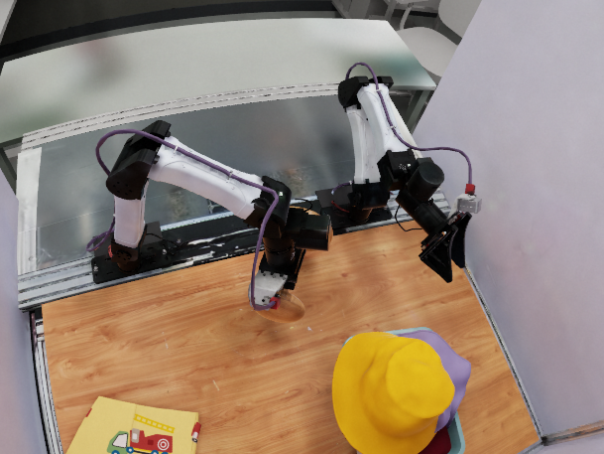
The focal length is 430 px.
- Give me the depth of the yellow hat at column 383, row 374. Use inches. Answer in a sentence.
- The depth is 26.8 in.
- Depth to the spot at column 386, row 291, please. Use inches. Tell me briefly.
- Estimated at 41.9 in.
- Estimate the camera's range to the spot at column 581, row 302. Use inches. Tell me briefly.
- 32.9 in, roughly.
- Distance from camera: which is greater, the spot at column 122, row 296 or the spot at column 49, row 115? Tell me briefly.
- the spot at column 49, row 115
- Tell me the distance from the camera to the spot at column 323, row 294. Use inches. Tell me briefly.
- Maybe 40.7 in.
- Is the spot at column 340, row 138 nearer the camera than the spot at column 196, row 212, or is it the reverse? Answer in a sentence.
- The spot at column 196, row 212 is closer to the camera.
